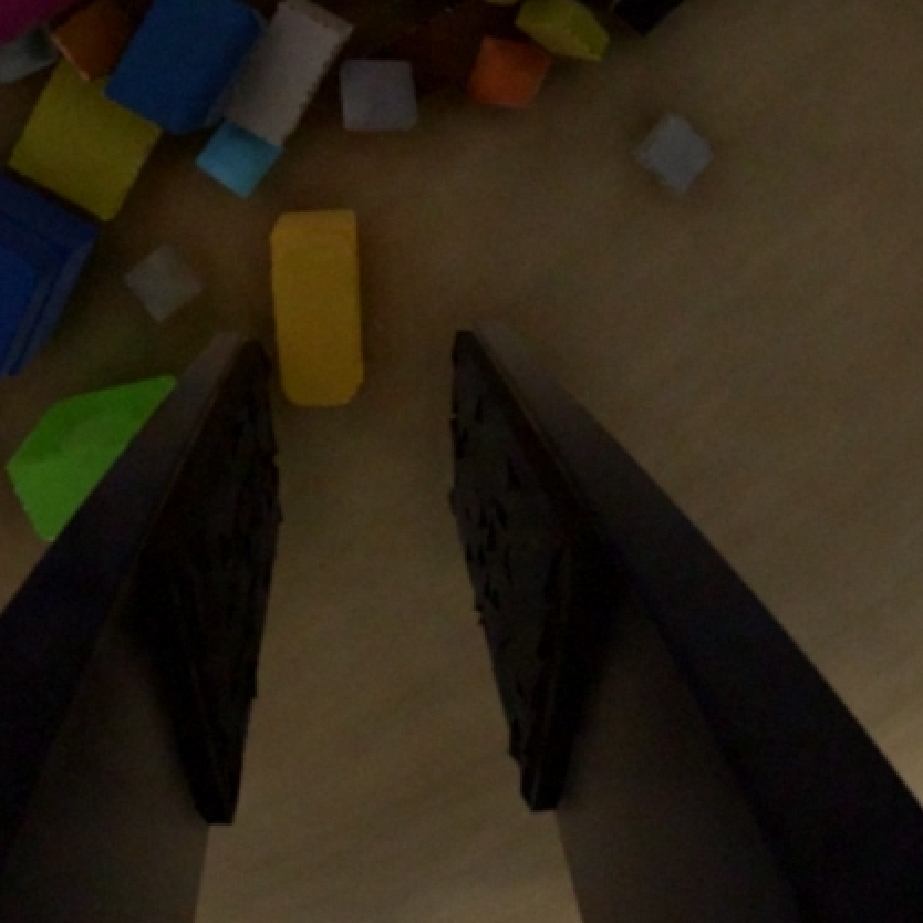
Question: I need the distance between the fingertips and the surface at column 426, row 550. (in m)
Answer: 0.035 m

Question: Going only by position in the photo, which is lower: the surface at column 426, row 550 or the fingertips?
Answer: the surface at column 426, row 550

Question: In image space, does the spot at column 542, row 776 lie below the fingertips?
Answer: yes

